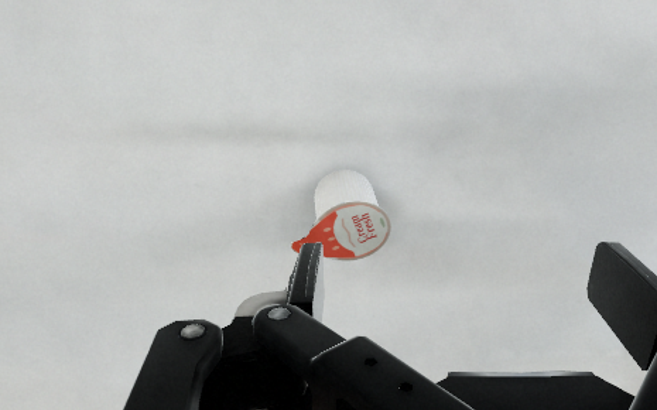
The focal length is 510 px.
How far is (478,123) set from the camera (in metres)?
0.229

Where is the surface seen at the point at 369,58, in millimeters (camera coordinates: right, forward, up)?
(17, 205, 57)

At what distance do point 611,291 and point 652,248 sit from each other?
0.652 feet

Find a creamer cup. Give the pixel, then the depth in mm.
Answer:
[356,226], 220 mm

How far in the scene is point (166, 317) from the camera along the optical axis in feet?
0.938

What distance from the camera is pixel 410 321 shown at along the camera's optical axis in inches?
12.45

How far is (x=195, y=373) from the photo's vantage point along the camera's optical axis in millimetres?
96

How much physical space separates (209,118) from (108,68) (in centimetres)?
3.9

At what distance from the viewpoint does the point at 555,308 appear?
32.8 cm

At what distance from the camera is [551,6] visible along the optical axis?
0.198 m

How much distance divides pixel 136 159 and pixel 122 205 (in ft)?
0.087

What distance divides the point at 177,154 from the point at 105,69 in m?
0.041

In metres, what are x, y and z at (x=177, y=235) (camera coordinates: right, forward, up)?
(-0.071, 0.250, -0.015)

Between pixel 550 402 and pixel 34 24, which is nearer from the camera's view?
pixel 550 402

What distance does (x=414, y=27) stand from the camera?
19.9 centimetres

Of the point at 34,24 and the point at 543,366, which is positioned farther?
the point at 543,366

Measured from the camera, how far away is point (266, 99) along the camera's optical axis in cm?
21.1
